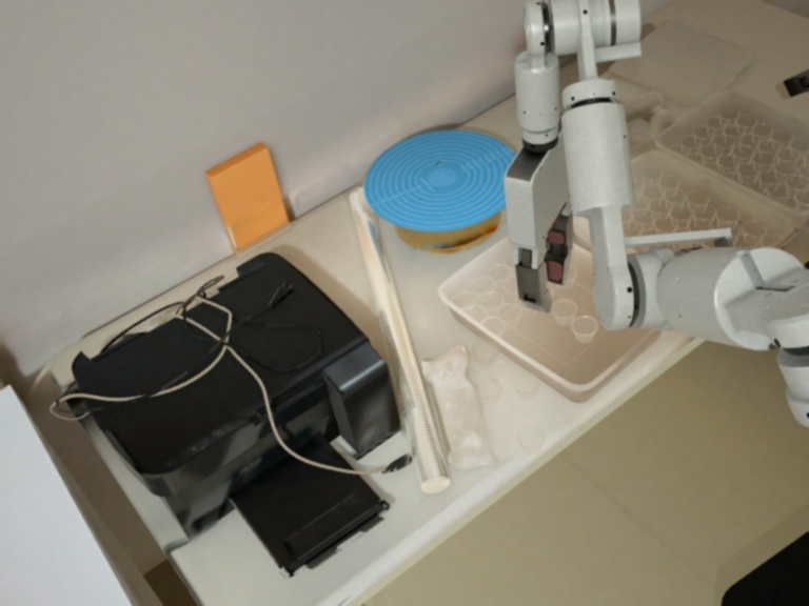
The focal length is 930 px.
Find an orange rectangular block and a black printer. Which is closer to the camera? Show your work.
Orange rectangular block: pixel (244, 217), depth ≈ 180.5 cm
Black printer: pixel (227, 423), depth ≈ 132.7 cm
Compare the depths: 132.7 < 180.5
Closer to the camera: black printer
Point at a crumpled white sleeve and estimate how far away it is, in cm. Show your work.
Location: (456, 361)
Endpoints: (437, 415), (479, 403)
Apparent span = √((479 − 437)² + (415 − 403)²) = 44 px
Real span ≈ 7.0 cm
Distance from the camera = focal length × real span / apparent span = 930 × 7.0 / 44 = 148.0 cm
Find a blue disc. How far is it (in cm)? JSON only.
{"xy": [458, 198], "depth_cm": 173.1}
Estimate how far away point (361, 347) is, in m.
1.415
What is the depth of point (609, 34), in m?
1.069
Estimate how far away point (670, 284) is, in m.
0.930
